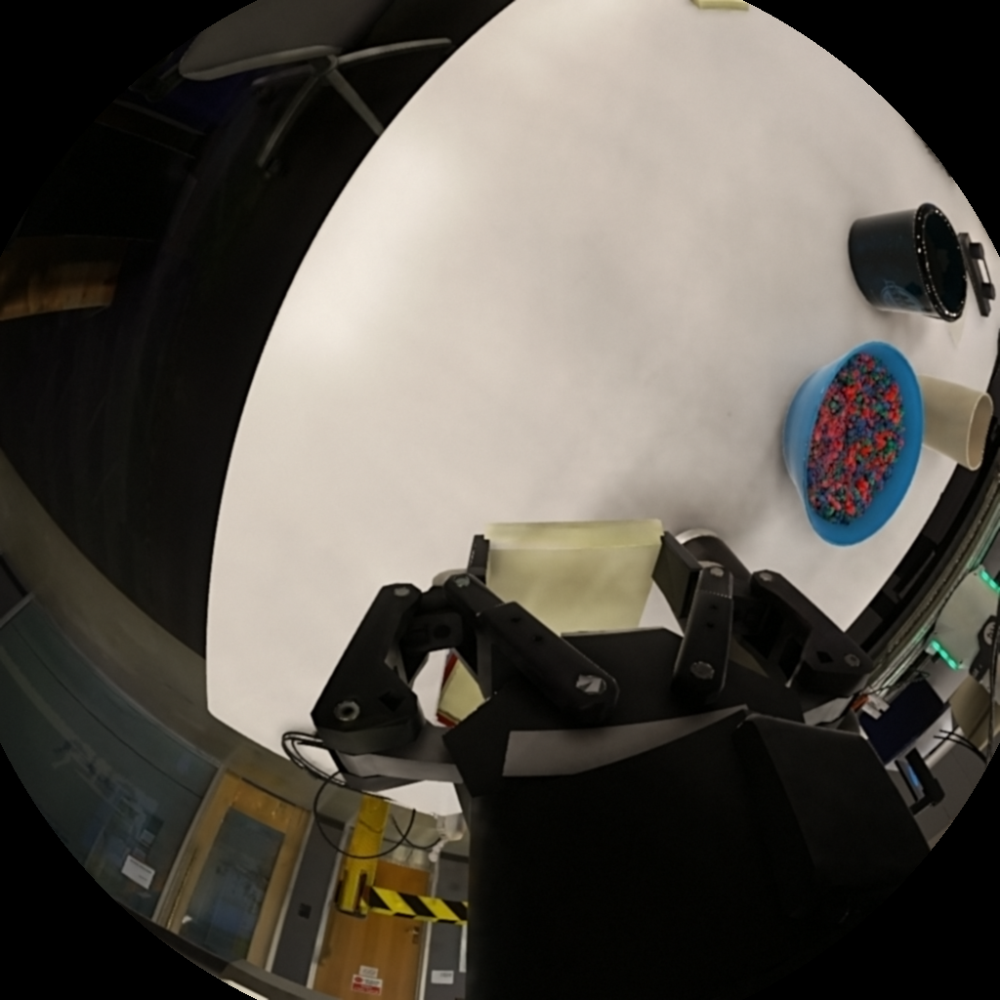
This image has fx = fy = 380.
how much left or right till im lined up with the dark blue mug at (876, 285)
A. right: 30 cm B. left: 30 cm
Answer:
A.
Up or down, in the image from the gripper's camera, to point the fingers at the dark blue mug at (876, 285)?
A. down B. up
Answer:
B.
Report the depth value at the dark blue mug at (876, 285).
A. 9 cm B. 18 cm C. 4 cm
Answer:
B.
